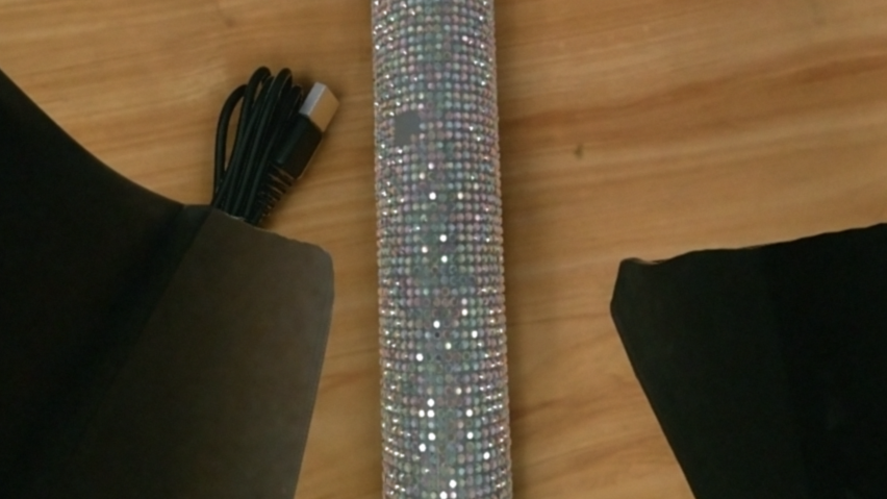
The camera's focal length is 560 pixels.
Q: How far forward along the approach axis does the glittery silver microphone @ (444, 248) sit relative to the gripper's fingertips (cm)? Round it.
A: 3 cm in the pointing direction.
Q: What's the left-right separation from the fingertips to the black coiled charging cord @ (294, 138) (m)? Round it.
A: 0.05 m to the left, more or less.
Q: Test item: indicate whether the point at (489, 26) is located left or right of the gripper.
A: I'm going with right.
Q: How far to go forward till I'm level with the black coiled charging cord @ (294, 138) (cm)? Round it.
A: Close to 8 cm.
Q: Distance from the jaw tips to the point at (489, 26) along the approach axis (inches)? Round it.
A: About 3 in, forward only.
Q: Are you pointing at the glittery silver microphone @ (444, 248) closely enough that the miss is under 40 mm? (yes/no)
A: Yes.
